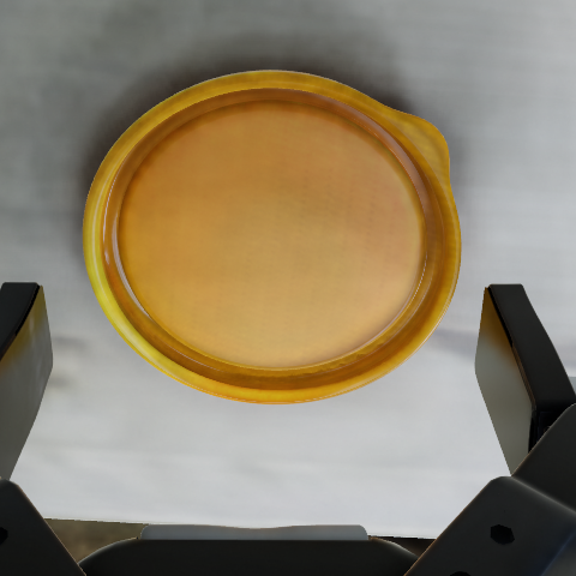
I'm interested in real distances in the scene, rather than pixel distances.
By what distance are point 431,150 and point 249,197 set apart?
0.126 feet

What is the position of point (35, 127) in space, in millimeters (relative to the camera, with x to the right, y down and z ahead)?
(-52, -33, 171)

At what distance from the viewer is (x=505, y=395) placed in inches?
6.05

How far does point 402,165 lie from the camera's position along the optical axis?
0.17 meters

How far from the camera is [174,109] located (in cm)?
16.2

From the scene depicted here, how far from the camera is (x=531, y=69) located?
16.4cm

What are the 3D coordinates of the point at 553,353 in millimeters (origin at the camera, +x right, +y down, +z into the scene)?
(45, 11, 146)

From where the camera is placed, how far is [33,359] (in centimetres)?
16.2

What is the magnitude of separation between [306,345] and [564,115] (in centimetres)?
7.5

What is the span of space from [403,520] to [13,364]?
0.12m

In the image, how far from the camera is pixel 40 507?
23.0 centimetres

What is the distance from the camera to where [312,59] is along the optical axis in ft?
0.54

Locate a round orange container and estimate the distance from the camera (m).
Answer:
(244, 225), 0.179 m

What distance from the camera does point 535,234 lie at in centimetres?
18.5
